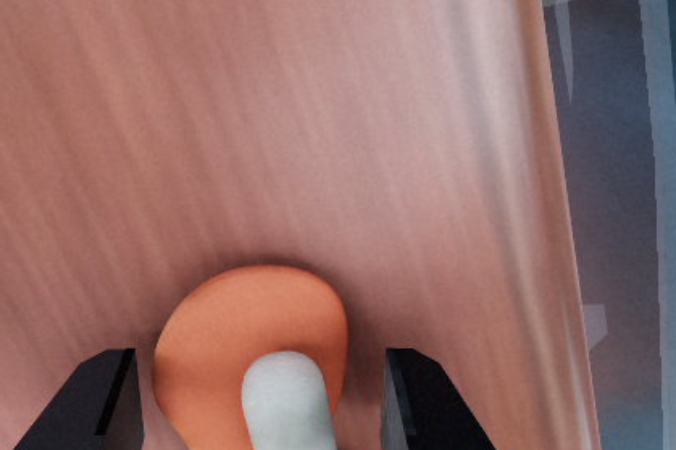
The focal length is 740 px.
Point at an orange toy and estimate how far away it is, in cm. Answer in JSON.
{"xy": [279, 384], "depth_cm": 13.5}
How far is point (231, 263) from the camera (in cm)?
15.0
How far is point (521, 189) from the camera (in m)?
0.143
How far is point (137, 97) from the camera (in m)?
0.135
